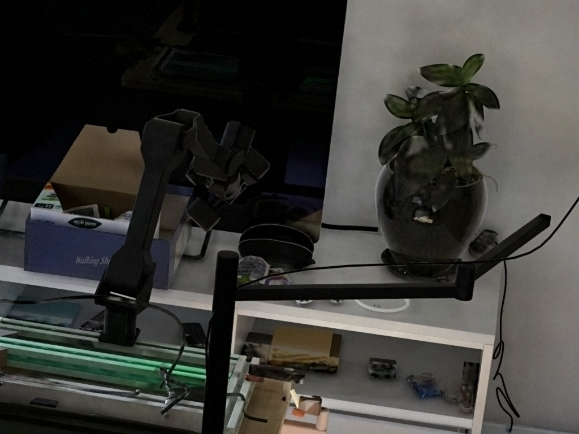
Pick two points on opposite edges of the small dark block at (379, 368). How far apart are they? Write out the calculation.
True size ≈ 6.0 cm
Edges: (368, 367), (396, 370)
Size in the image = √((396 - 368)² + (370 - 367)²) = 28 px
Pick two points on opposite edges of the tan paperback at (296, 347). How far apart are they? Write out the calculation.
True size ≈ 12.9 cm
Edges: (271, 345), (330, 350)
Size in the image = √((330 - 271)² + (350 - 345)²) = 59 px
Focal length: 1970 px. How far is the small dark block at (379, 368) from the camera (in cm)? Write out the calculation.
Depth = focal length · true size / size in the image = 1970 · 6.0 / 28 = 422.1 cm
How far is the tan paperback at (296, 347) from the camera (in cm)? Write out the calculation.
Depth = focal length · true size / size in the image = 1970 · 12.9 / 59 = 430.7 cm
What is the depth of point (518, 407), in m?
4.672
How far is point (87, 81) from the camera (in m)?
4.246
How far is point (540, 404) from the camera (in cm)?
466.4
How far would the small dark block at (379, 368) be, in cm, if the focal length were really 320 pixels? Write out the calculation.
Depth = focal length · true size / size in the image = 320 · 6.0 / 28 = 68.6 cm
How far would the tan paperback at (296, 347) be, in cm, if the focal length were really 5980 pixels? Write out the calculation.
Depth = focal length · true size / size in the image = 5980 · 12.9 / 59 = 1307.5 cm
